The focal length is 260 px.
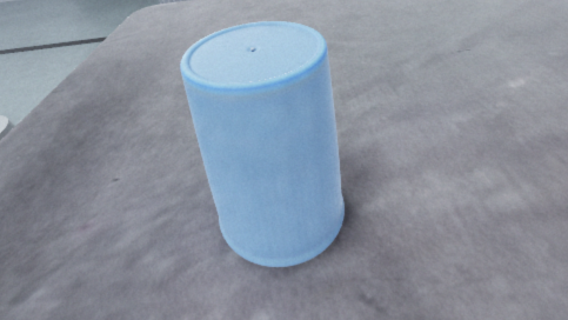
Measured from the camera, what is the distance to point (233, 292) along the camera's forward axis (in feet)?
0.466

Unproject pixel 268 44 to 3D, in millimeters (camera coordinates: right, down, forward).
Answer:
(-6, -45, 102)

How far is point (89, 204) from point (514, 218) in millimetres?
282

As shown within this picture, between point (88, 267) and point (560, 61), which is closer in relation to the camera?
point (88, 267)

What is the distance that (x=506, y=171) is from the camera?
0.180 metres

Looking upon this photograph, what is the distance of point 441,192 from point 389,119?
7.9 cm

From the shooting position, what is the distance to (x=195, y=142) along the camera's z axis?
0.230m

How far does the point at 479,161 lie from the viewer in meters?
0.188

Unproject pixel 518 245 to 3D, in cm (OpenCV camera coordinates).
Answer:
(12.8, 4.7, 14.6)

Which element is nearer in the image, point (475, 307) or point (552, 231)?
point (475, 307)

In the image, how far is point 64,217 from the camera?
0.187m

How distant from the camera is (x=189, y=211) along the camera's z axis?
18.1 cm

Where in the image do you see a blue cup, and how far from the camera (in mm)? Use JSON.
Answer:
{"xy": [261, 111], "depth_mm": 86}

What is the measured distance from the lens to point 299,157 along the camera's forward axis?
4.02 inches

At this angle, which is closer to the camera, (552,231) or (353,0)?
(552,231)

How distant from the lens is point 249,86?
8.1 cm

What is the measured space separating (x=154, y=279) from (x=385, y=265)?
13.0 centimetres

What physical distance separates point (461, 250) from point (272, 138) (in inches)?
5.09
